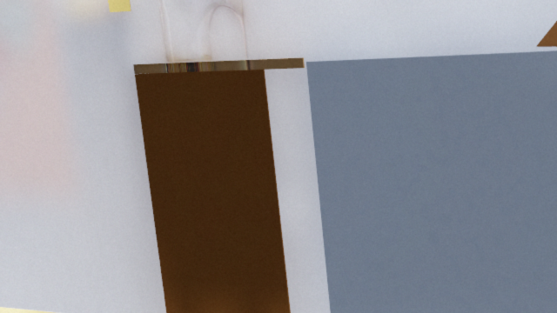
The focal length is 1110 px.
Question: what is distance of the spot at [555, 38] to the camera
Answer: 9.4 feet.

Question: Estimate how far from the lens the spot at [551, 36] is.
Answer: 9.4 feet.

Question: How far off is the spot at [548, 45] from whoever took this picture?
Answer: 9.4 feet.

